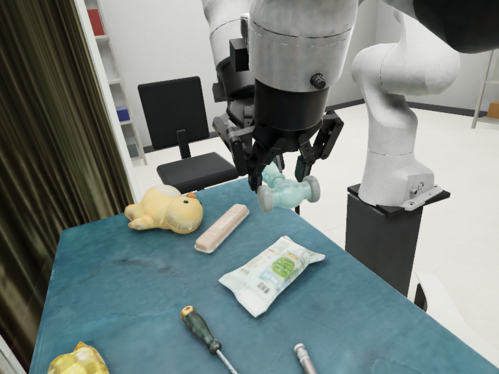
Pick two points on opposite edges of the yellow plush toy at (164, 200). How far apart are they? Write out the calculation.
Actual size ≈ 11.9 cm
Opposite edges: (162, 228), (166, 185)
Size in the image = √((166 - 162)² + (228 - 185)²) = 43 px
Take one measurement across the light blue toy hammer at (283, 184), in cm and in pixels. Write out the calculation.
Actual size ≈ 7.4 cm
Opposite edges: (257, 189), (316, 178)
Size in the image = √((316 - 257)² + (189 - 178)²) = 60 px
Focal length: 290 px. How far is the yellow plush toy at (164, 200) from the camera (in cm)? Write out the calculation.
Depth = focal length × actual size / size in the image = 290 × 11.9 / 43 = 80.3 cm
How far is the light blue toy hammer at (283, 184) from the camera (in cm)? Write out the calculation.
Depth = focal length × actual size / size in the image = 290 × 7.4 / 60 = 35.8 cm
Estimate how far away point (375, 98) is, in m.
0.710
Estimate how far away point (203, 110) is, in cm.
199.5
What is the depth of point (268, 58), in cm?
24.1
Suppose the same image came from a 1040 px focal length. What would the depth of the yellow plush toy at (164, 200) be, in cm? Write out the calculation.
Depth = focal length × actual size / size in the image = 1040 × 11.9 / 43 = 287.8 cm
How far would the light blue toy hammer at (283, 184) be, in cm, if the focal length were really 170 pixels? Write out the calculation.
Depth = focal length × actual size / size in the image = 170 × 7.4 / 60 = 21.0 cm
